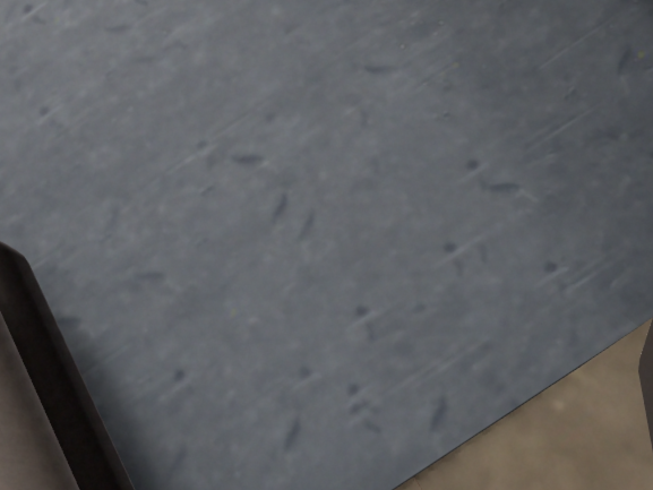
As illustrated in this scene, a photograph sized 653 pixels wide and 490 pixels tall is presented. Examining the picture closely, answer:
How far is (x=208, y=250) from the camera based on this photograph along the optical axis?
743 mm

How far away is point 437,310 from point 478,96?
0.593ft

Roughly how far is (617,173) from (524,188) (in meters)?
0.070

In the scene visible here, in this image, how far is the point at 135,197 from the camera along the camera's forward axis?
76.9 centimetres

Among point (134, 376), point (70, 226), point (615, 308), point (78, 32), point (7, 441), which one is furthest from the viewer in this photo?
point (78, 32)

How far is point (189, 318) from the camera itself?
2.391 feet

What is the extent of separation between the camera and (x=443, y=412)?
26.52 inches

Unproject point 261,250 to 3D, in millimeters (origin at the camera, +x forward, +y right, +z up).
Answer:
(735, -52, -5)

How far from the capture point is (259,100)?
0.775 meters

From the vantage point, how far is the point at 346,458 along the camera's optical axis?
67.6 centimetres

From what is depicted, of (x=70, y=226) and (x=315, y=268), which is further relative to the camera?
(x=70, y=226)

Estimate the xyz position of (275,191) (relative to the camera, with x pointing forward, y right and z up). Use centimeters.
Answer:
(74.8, -4.2, 4.4)

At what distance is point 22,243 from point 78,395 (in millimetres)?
188

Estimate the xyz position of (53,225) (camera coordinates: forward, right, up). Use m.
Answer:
(0.775, -0.235, 0.017)

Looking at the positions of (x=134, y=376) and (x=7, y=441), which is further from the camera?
(x=134, y=376)

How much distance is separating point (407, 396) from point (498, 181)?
0.602ft

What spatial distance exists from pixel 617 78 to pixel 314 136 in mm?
246

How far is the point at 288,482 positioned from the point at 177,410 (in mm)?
105

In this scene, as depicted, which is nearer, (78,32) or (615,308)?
(615,308)

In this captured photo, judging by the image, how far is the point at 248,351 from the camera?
71.2 cm

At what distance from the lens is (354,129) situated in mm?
752

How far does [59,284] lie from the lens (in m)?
0.758

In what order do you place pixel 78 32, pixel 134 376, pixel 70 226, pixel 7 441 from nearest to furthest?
pixel 7 441, pixel 134 376, pixel 70 226, pixel 78 32
